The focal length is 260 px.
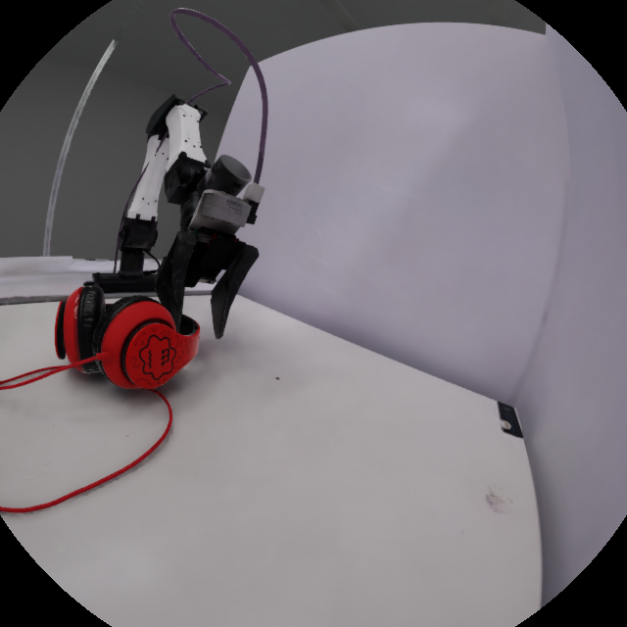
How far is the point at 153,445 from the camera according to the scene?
0.493 feet

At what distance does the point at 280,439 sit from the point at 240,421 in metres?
0.040

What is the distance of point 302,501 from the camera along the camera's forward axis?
14.3cm

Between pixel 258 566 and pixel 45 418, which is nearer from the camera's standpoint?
pixel 258 566

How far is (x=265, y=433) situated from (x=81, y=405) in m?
0.172

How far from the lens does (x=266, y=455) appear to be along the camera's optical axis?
0.592 ft

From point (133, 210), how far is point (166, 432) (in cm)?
49.8

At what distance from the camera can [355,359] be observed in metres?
0.430

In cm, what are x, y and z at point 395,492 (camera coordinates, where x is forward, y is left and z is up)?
(16.1, -6.4, -14.1)

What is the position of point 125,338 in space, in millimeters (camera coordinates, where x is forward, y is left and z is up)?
(168, 151, -20)

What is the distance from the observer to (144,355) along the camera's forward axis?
17.7cm

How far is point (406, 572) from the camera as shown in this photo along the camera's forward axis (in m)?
0.090

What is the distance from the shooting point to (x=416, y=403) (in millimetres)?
315

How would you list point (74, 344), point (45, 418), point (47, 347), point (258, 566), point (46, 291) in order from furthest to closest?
point (46, 291) > point (47, 347) > point (74, 344) > point (45, 418) > point (258, 566)

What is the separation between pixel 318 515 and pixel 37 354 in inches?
13.33

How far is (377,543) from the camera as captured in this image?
11.4 cm

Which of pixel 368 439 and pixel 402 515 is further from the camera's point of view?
pixel 368 439

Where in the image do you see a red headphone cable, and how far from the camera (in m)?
(103,481), 0.098 m
